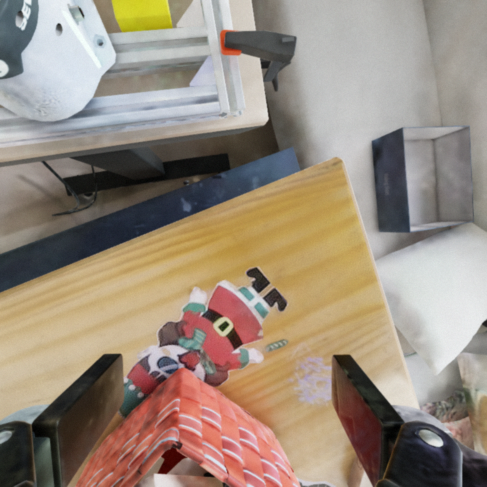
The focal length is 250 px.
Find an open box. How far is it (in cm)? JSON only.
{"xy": [429, 173], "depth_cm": 90.9}
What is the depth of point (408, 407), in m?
0.076
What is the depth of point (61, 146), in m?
0.378
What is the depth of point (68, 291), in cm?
19.1
